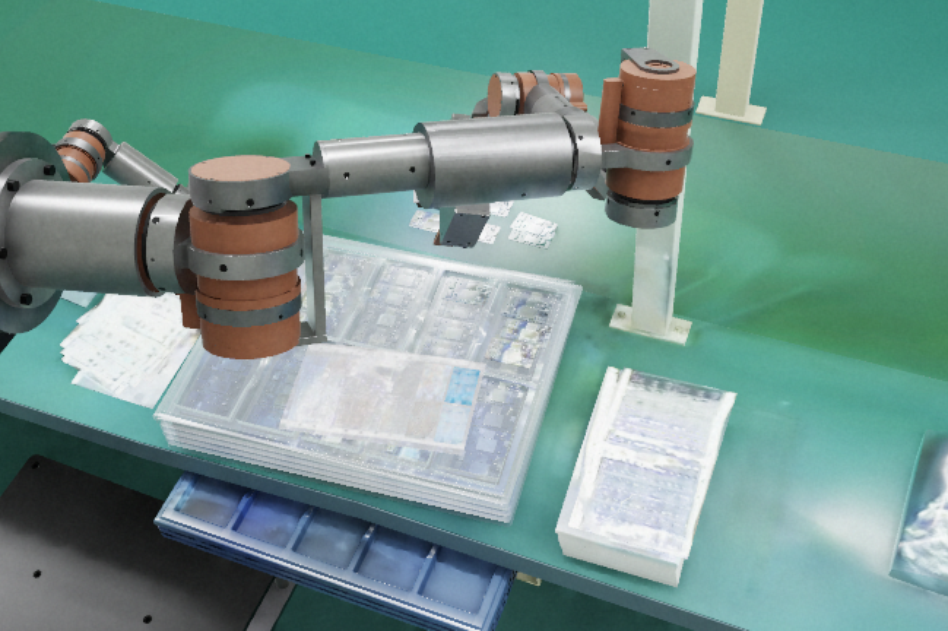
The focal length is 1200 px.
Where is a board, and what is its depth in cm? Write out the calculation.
Position in the image: (528, 352)
Edges: (488, 347), (534, 357)
Span in the image = sqrt((534 - 488)^2 + (357 - 347)^2) = 47 px
True span: about 6.0 cm
Distance from the camera = focal length * true span / span in the image = 1200 * 6.0 / 47 = 153.2 cm
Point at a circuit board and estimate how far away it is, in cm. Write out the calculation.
Position in the image: (463, 288)
Edges: (444, 288), (489, 296)
Span in the image = sqrt((489 - 444)^2 + (296 - 288)^2) = 46 px
True span: about 6.1 cm
Distance from the camera = focal length * true span / span in the image = 1200 * 6.1 / 46 = 159.1 cm
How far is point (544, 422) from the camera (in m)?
1.51
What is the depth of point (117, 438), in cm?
157.1
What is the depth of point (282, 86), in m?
2.01
